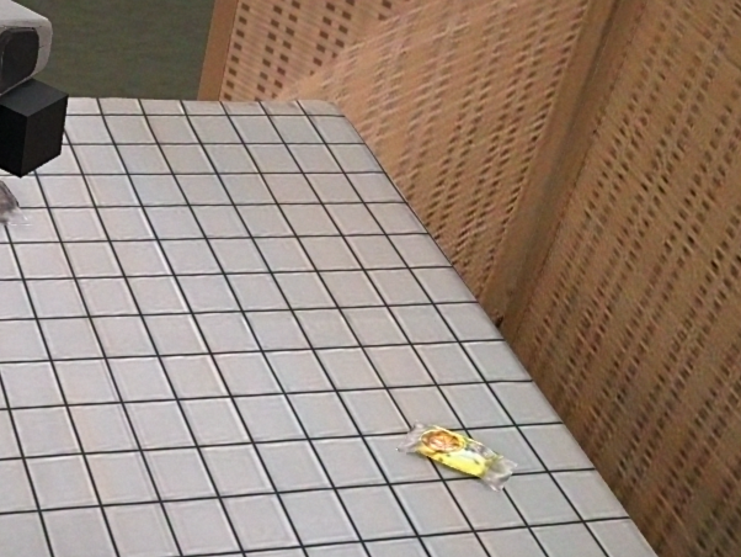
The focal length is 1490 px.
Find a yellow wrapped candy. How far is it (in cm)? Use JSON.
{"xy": [469, 454], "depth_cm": 97.3}
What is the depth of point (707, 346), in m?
1.304
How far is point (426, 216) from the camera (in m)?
1.676
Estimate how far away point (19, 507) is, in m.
0.882
